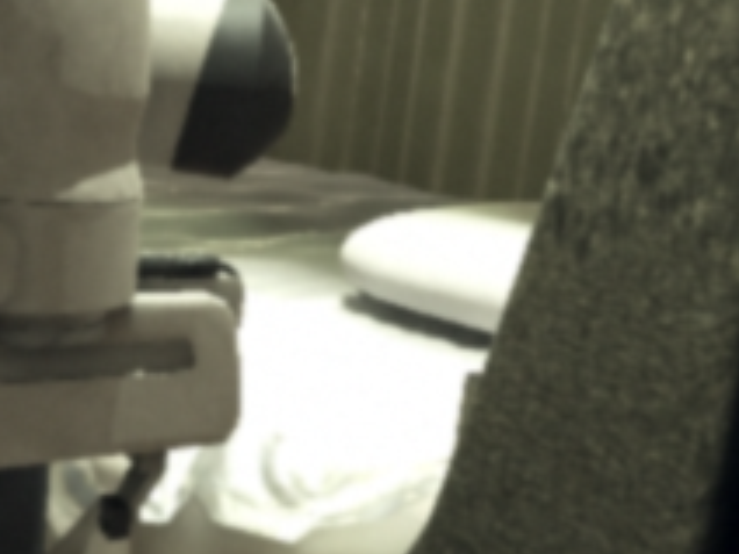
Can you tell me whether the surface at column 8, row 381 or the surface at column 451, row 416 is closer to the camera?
the surface at column 8, row 381

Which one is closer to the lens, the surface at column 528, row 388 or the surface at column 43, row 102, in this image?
the surface at column 43, row 102

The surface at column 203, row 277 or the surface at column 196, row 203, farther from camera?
the surface at column 196, row 203

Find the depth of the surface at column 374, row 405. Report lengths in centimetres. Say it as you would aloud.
one hundred fifteen centimetres

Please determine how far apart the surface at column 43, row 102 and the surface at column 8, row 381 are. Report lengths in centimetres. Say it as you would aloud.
twelve centimetres

